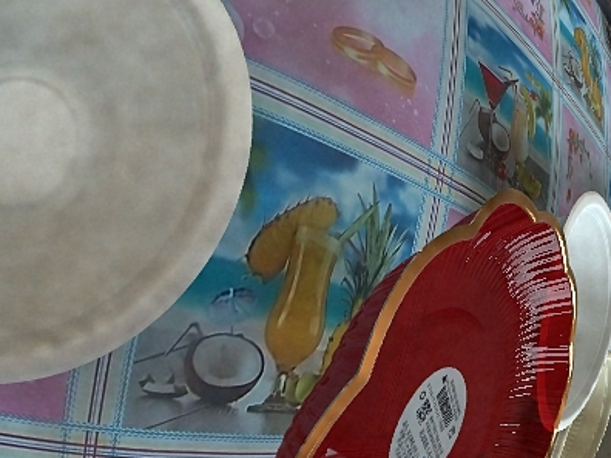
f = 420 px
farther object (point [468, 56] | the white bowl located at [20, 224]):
Point [468, 56].
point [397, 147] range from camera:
0.20 m.
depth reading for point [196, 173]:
0.11 m.
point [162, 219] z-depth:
0.11 m.
